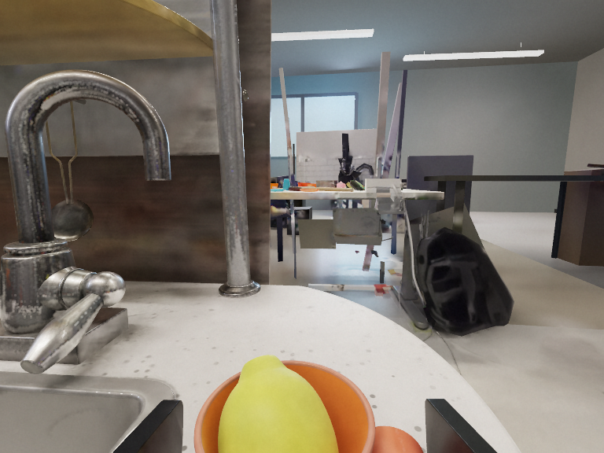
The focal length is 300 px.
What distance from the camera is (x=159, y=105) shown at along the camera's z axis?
29.9cm

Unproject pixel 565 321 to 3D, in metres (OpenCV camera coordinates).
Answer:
(1.300, 0.467, 1.460)

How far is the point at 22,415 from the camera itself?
0.554 feet

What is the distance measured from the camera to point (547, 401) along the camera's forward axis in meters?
0.93

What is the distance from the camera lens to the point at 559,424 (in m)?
0.84

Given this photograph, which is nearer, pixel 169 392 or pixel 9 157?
pixel 169 392

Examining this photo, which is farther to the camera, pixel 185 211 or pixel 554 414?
pixel 554 414

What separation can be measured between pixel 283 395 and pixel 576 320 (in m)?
1.98

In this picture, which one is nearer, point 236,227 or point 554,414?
point 236,227

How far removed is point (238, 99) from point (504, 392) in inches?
46.92

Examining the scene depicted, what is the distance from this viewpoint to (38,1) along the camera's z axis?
0.20m

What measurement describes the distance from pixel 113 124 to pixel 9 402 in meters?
0.25

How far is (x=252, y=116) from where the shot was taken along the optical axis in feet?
1.04

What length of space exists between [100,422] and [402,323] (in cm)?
145.3

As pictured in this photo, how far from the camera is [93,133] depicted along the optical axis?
0.31 metres

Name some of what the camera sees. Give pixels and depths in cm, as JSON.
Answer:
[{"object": "tap lever", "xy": [45, 347], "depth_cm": 16.2}, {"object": "faucet", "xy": [31, 125], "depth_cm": 19.5}, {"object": "hanging utensil", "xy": [71, 223], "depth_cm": 29.0}]

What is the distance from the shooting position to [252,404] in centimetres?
9.4

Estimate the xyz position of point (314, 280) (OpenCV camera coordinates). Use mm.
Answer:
(85, 377, 2077)
